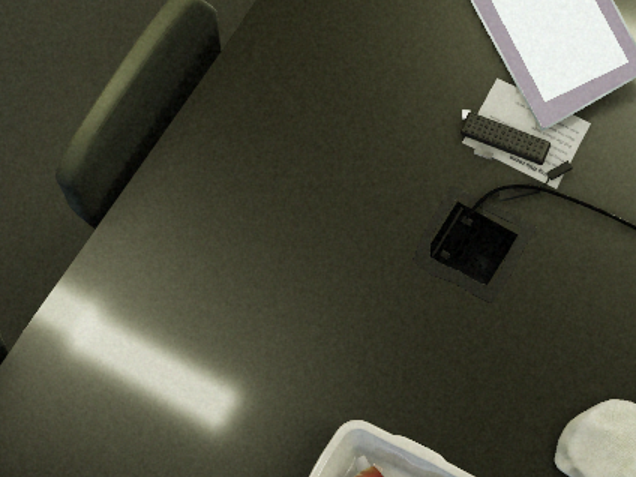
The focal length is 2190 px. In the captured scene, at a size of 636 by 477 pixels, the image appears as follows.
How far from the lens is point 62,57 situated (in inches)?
188.36

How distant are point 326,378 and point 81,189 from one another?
1.772ft

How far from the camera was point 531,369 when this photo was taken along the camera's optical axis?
146.17 inches

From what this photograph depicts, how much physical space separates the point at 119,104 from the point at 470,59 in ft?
2.077

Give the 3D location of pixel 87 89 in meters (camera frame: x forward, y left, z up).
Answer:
(4.755, 0.499, 0.324)

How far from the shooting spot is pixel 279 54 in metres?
3.942

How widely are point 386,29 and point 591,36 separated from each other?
37.3cm

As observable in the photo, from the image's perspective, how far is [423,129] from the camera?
3.870 metres

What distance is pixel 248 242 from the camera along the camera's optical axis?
3.833 meters

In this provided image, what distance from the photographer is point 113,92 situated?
149.02 inches

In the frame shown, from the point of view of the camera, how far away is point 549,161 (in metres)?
3.827

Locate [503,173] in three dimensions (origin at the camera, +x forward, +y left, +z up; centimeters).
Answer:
(383.0, -32.5, 11.4)

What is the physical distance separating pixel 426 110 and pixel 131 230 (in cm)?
56.4

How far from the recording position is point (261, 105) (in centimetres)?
391.3

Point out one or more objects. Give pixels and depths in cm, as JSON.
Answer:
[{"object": "tablet", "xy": [531, 12], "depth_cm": 389.1}, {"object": "loose paper", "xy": [512, 108], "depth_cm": 386.5}]
